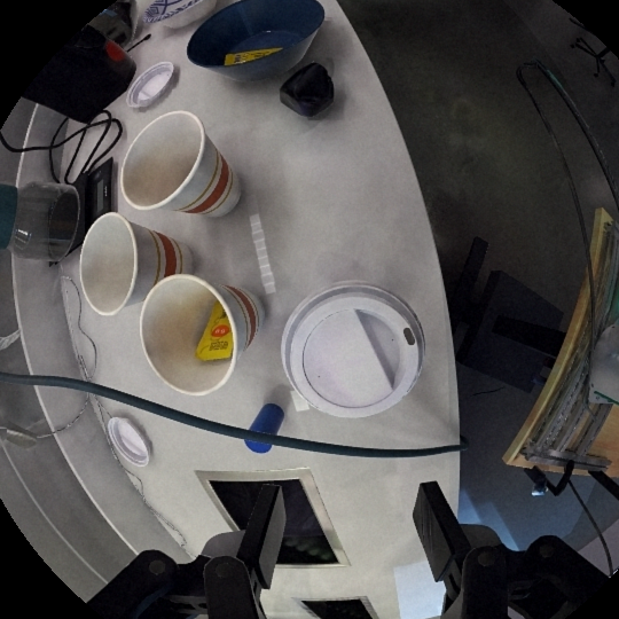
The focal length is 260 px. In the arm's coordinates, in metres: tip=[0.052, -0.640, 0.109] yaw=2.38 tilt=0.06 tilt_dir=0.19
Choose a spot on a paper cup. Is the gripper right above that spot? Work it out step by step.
Paper cup: at (175, 342)
Going straight down, the gripper lands at: (348, 411)
Gap right in the picture: about -0.151 m
Gap up in the picture: about 0.035 m
Picture right, in the arm's axes = (cos(yaw), sin(yaw)) = (cos(2.38), sin(2.38)) = (-0.724, 0.690)
Picture up, in the arm's axes = (-sin(yaw), cos(yaw)) = (-0.690, -0.724)
Move = gap right * picture right + gap up * picture up = -0.151 * (-0.724, 0.690) + 0.035 * (-0.690, -0.724) = (0.085, -0.130) m
Goal = tip + move = (0.052, -0.640) + (0.085, -0.130) = (0.137, -0.770) m
Length of the move = sqrt(0.085^2 + (-0.130)^2) = 0.155 m
Lined up (within 0.02 m)? 0.155 >= 0.02, so no
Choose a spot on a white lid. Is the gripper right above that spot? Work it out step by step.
White lid: at (323, 358)
Going straight down, the gripper lands at: (348, 411)
Gap right in the picture: about -0.014 m
Gap up in the picture: about 0.041 m
Picture right, in the arm's axes = (cos(yaw), sin(yaw)) = (cos(2.38), sin(2.38)) = (-0.724, 0.690)
Picture up, in the arm's axes = (-sin(yaw), cos(yaw)) = (-0.690, -0.724)
Move = gap right * picture right + gap up * picture up = -0.014 * (-0.724, 0.690) + 0.041 * (-0.690, -0.724) = (-0.018, -0.039) m
Goal = tip + move = (0.052, -0.640) + (-0.018, -0.039) = (0.034, -0.679) m
Length of the move = sqrt((-0.018)^2 + (-0.039)^2) = 0.043 m
Lined up (within 0.02 m)? 0.043 >= 0.02, so no
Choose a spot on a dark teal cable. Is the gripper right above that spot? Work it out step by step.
Dark teal cable: at (88, 385)
Going straight down, the gripper lands at: (348, 411)
Gap right in the picture: about -0.196 m
Gap up in the picture: about 0.014 m
Picture right, in the arm's axes = (cos(yaw), sin(yaw)) = (cos(2.38), sin(2.38)) = (-0.724, 0.690)
Picture up, in the arm's axes = (-sin(yaw), cos(yaw)) = (-0.690, -0.724)
Move = gap right * picture right + gap up * picture up = -0.196 * (-0.724, 0.690) + 0.014 * (-0.690, -0.724) = (0.132, -0.145) m
Goal = tip + move = (0.052, -0.640) + (0.132, -0.145) = (0.184, -0.785) m
Length of the move = sqrt(0.132^2 + (-0.145)^2) = 0.196 m
Lined up (within 0.02 m)? 0.196 >= 0.02, so no
